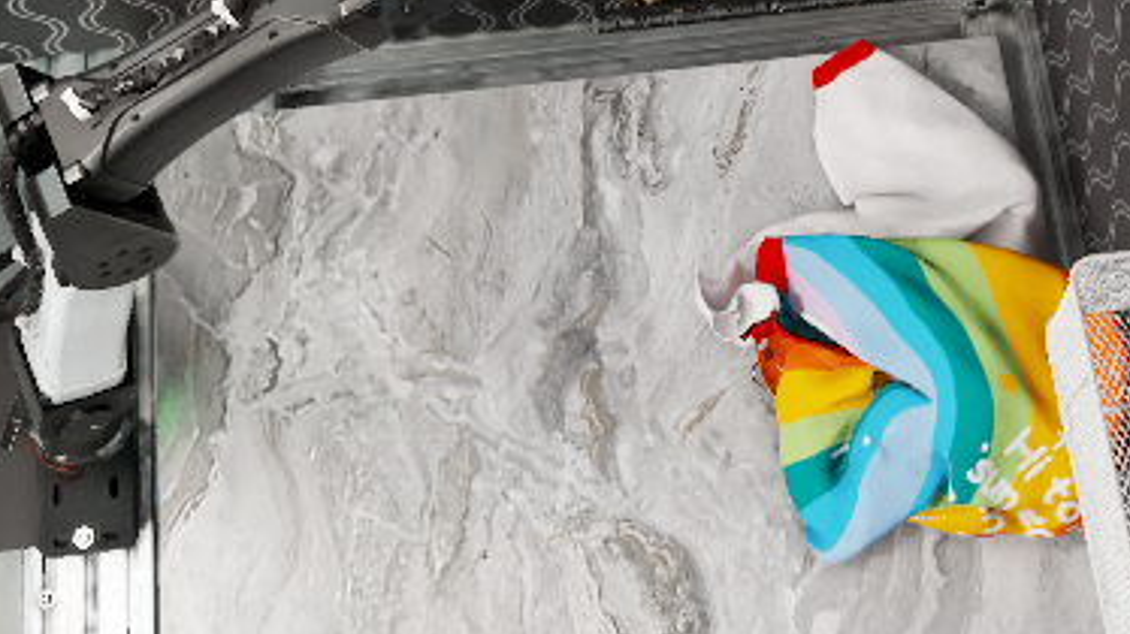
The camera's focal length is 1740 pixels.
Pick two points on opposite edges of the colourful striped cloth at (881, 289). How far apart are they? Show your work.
Physical size ≈ 38.8 cm
Endpoints: (852, 45), (910, 521)
Size in the image = √((910 - 852)² + (521 - 45)²) = 480 px
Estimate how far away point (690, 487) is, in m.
1.31
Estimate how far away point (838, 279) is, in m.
1.30
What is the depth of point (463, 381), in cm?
133.5
